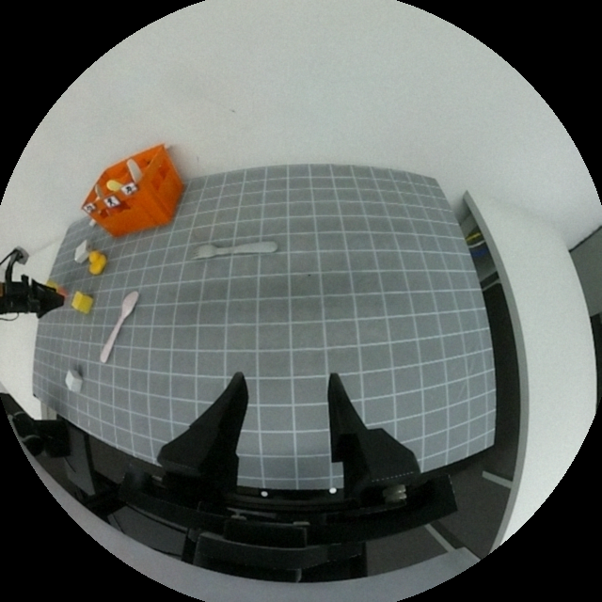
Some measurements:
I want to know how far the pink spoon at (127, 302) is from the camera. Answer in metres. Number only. 0.311
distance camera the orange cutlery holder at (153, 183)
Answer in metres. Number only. 0.335
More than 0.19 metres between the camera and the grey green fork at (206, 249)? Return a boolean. True
